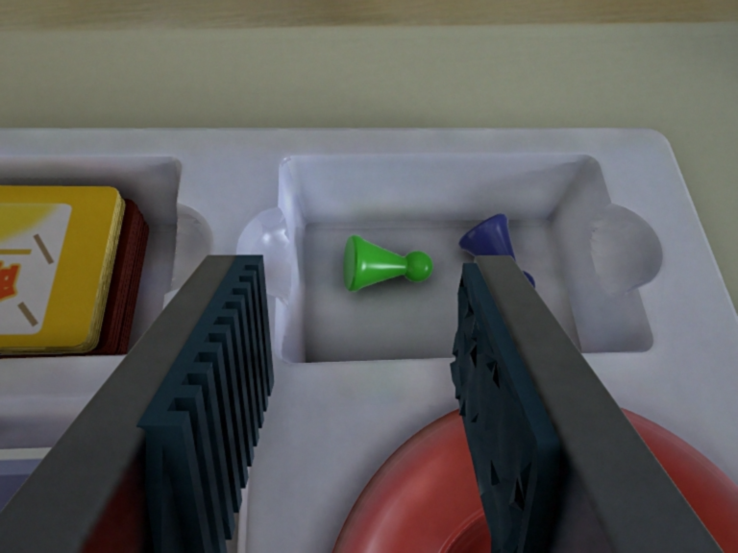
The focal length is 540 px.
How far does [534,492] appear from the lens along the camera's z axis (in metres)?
0.048

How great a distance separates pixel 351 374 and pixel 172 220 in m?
0.084

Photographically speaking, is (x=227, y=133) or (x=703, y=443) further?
(x=227, y=133)

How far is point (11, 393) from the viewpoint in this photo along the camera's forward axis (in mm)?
119

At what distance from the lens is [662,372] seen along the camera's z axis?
130 mm

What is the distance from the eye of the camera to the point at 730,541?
0.116 meters

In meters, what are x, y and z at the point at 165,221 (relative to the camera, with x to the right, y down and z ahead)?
(-0.065, -0.018, 0.171)

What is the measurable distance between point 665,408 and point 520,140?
84 millimetres

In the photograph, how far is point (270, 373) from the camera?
0.296 ft

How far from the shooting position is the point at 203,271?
0.078m

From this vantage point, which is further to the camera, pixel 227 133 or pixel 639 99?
pixel 639 99

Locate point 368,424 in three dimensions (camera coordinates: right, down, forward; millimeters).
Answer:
(0, 33, 121)

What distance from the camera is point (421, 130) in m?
0.161

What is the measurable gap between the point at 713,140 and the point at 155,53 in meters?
0.219

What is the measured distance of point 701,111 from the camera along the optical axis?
21.3 centimetres

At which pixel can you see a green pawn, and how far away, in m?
[365,262], 0.153 m

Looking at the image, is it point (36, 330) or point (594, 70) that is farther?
point (594, 70)
